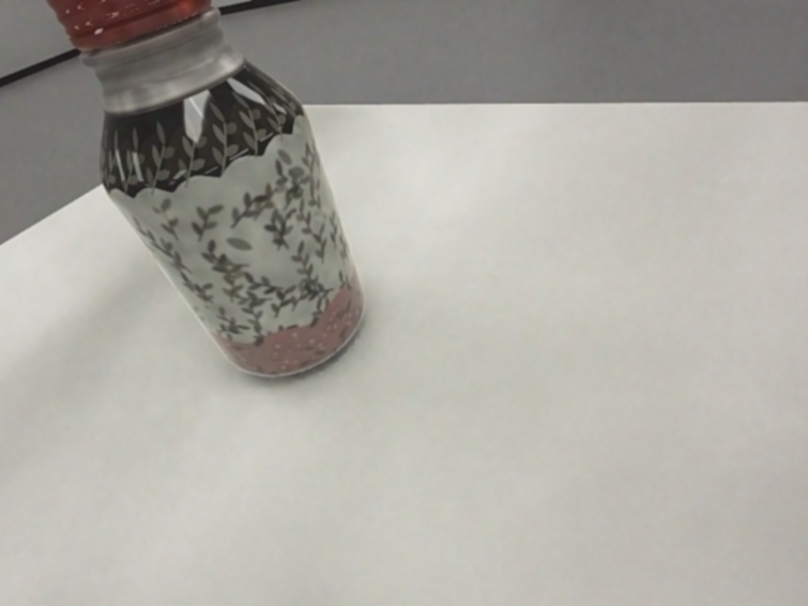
The estimate for the length of the red-capped bottle at (x=211, y=152) is 108 mm.
To grasp the red-capped bottle at (x=211, y=152), the gripper must open about 59 mm.
